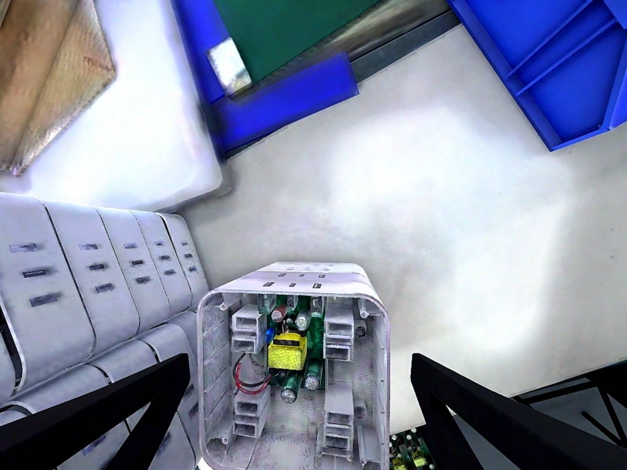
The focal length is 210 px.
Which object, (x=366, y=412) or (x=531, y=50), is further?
(x=531, y=50)

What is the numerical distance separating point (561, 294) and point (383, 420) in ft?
0.615

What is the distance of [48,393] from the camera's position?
0.297ft

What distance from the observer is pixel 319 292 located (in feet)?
0.317

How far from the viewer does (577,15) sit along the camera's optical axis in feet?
0.388

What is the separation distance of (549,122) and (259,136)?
237 mm

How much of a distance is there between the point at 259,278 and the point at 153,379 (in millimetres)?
63

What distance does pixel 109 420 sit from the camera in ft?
0.191

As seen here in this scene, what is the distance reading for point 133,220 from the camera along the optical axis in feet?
0.517

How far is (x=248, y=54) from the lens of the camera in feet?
0.640

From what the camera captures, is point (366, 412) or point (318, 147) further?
point (318, 147)

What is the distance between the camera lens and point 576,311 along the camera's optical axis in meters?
0.168

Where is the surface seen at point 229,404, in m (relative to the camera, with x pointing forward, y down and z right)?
(0.128, 0.103, -0.051)

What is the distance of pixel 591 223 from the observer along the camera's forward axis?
0.165 metres

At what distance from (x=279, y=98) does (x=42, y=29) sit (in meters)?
0.212

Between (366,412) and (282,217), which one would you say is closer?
(366,412)

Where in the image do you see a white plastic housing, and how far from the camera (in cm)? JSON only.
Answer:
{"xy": [104, 296], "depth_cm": 12.0}

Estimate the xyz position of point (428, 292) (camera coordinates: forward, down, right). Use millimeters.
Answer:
(183, 50, 100)
